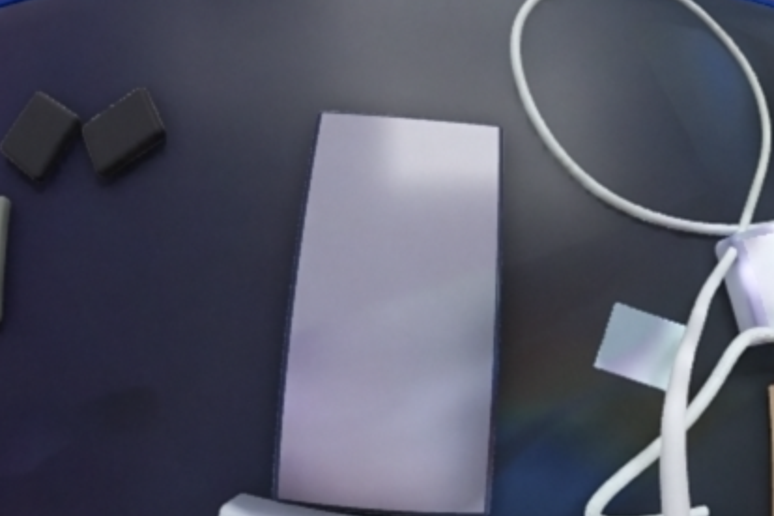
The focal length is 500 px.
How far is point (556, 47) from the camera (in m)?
0.25
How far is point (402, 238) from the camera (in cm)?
20.0
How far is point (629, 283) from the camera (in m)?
0.21
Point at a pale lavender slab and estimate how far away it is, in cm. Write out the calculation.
Pixel: (408, 204)
Edge pixels: (288, 307), (498, 322)
Apparent size = sqrt((498 - 288)^2 + (322 - 307)^2) = 211 px
Actual size ≈ 8.3 cm
Distance = focal length * actual size / apparent size = 500 * 8.3 / 211 = 19.7 cm
